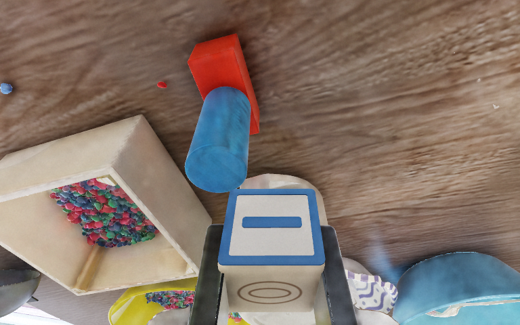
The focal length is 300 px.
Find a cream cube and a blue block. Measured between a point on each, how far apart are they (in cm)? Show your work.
Cream cube: pixel (273, 237), depth ~ 8.7 cm
Blue block: pixel (225, 106), depth ~ 15.8 cm
Gap in the image plane ~ 5.6 cm
Depth gap = 15.8 - 8.7 = 7.1 cm
Total distance = sqrt(gap in the image plane**2 + depth gap**2) = sqrt(5.6**2 + 7.1**2) = 9.0 cm
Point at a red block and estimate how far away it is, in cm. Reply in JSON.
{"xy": [226, 71], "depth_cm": 17.0}
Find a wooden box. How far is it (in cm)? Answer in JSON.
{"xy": [108, 218], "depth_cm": 28.4}
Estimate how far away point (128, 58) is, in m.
0.20
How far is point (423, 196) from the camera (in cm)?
28.0
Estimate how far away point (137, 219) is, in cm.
28.6
